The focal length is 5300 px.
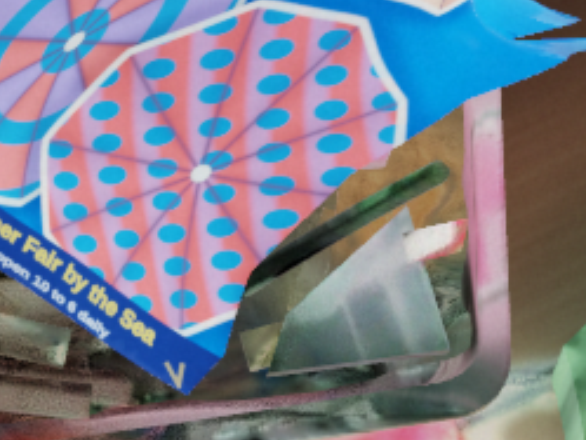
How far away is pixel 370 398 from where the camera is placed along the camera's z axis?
6.499ft

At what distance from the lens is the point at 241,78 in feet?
6.536

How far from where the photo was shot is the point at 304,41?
2.002 meters

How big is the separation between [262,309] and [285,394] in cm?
3.5

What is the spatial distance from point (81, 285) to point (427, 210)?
14.3 centimetres

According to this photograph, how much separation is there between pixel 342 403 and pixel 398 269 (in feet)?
0.182

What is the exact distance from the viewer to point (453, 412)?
6.500 feet

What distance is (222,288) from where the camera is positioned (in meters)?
1.965

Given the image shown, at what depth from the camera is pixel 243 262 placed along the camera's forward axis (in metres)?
1.968

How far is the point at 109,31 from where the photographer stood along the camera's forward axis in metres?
1.995

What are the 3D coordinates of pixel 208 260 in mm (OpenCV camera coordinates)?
(-31, 15, 1967)

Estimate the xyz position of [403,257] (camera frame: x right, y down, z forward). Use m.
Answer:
(0.042, 0.014, 1.993)

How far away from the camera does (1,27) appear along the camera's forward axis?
6.541ft
